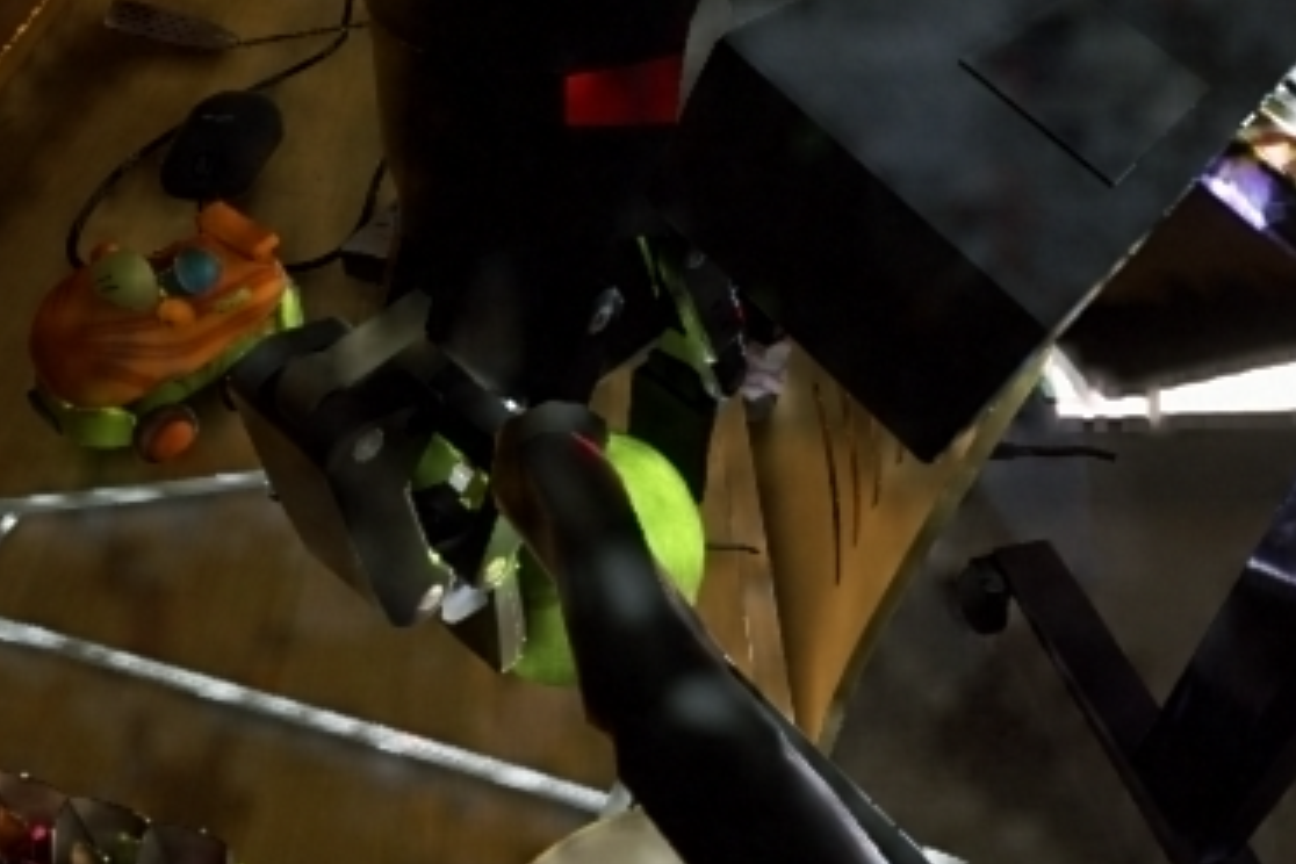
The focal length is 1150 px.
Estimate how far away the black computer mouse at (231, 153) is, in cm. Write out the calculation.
Real size ≈ 5.8 cm
Opposite edges: (181, 122), (261, 172)
Apparent size = sqrt((261 - 181)^2 + (172 - 122)^2) = 94 px
Distance from the camera = focal length * real size / apparent size = 1150 * 5.8 / 94 = 71.0 cm
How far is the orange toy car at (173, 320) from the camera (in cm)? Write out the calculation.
Real size ≈ 12.6 cm
Opposite edges: (56, 428), (271, 232)
Apparent size = sqrt((271 - 56)^2 + (428 - 232)^2) = 291 px
Distance from the camera = focal length * real size / apparent size = 1150 * 12.6 / 291 = 49.8 cm
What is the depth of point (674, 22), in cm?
15.5
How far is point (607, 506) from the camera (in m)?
0.091
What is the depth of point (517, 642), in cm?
25.1
